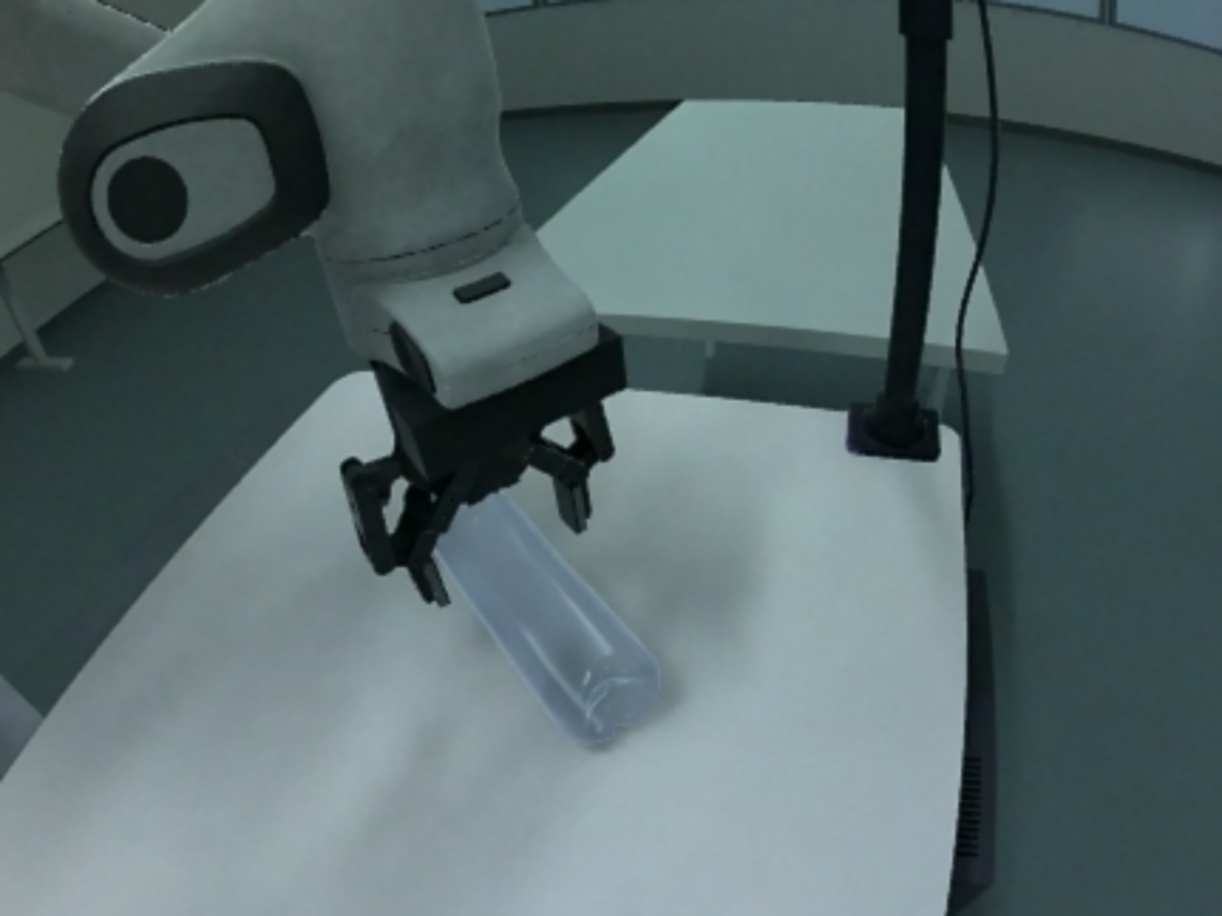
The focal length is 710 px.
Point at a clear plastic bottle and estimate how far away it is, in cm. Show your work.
Position in the image: (531, 585)
Opposite edges: (504, 653), (584, 581)
Size in the image = √((584 - 504)² + (653 - 581)²) = 108 px
Real size ≈ 5.9 cm
Depth = focal length · real size / size in the image = 710 · 5.9 / 108 = 38.8 cm
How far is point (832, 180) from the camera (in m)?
1.01
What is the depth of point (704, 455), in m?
0.54
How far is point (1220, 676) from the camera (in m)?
0.97
